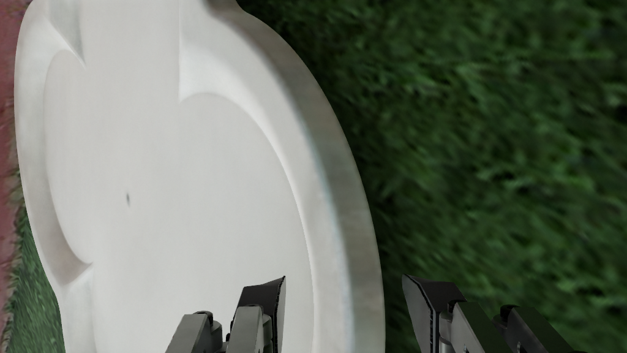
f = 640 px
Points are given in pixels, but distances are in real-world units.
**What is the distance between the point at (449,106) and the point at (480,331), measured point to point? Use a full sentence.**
Taking depth into account, the point at (449,106) and the point at (480,331) are 10.4 cm apart.

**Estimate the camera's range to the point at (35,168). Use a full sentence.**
The estimated depth of the point at (35,168) from the camera is 58.1 cm.

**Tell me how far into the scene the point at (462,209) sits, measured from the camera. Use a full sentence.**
The image puts the point at (462,209) at a depth of 22.5 cm.

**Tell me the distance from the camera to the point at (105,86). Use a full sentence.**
The distance from the camera to the point at (105,86) is 42.8 cm.

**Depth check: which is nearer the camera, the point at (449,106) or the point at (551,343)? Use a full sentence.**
In the depth comparison of the point at (449,106) and the point at (551,343), the closer one is the point at (551,343).

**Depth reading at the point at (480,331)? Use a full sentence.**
Measured from the camera, the point at (480,331) is 13.9 cm away.

